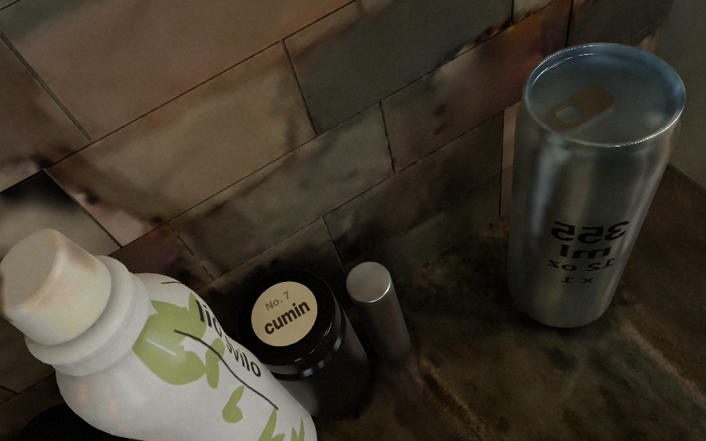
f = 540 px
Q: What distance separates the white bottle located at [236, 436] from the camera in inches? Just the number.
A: 8.1
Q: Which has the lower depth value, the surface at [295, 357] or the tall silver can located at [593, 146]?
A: tall silver can located at [593, 146]
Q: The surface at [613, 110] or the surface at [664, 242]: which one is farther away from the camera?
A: surface at [664, 242]
